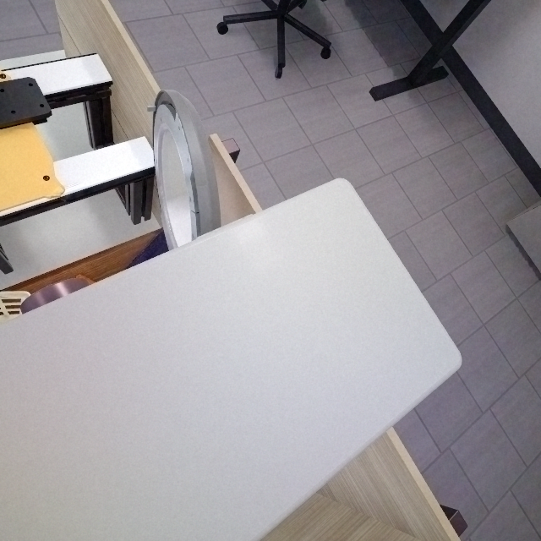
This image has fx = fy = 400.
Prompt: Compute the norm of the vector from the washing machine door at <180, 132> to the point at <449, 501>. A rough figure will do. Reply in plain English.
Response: Just about 185 cm.

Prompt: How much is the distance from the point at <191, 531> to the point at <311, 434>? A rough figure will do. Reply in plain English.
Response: It's about 7 cm.

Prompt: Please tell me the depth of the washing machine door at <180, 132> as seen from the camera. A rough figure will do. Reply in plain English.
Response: 41 cm from the camera.

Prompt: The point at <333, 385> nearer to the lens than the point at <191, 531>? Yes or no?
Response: no

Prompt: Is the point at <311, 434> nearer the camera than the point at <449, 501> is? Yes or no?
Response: yes

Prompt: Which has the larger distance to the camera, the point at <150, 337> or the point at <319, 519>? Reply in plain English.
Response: The point at <319, 519>, by depth.

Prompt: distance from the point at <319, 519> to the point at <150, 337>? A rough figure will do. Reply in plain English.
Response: I get 59 cm.

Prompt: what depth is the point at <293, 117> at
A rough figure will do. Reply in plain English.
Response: About 204 cm from the camera.

